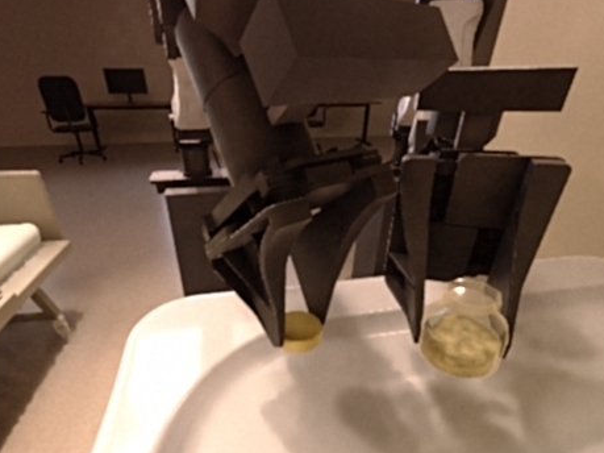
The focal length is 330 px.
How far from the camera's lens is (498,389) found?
25.1 cm

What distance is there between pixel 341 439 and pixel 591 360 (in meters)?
0.24

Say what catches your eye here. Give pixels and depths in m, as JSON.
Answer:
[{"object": "bottle", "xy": [463, 350], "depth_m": 0.180}]

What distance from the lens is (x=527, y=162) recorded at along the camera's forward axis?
22.8 centimetres

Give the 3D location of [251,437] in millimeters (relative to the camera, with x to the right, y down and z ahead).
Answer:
(-34, 145, 203)

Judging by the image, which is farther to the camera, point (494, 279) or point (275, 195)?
point (494, 279)

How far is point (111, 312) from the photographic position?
1.75 metres

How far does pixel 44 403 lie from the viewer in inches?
46.84

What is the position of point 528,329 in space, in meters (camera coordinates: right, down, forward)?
(0.219, 0.105, 0.320)

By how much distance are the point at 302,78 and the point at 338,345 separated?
0.768 feet

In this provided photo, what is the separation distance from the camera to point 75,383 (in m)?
1.29

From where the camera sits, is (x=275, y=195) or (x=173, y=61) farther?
(x=173, y=61)

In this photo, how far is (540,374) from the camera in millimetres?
267

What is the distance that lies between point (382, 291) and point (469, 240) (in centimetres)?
11.8

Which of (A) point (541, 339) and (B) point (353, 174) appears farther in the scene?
(A) point (541, 339)

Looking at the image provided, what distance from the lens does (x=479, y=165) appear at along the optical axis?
0.23m

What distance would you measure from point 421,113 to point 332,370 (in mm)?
304

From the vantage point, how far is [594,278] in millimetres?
388
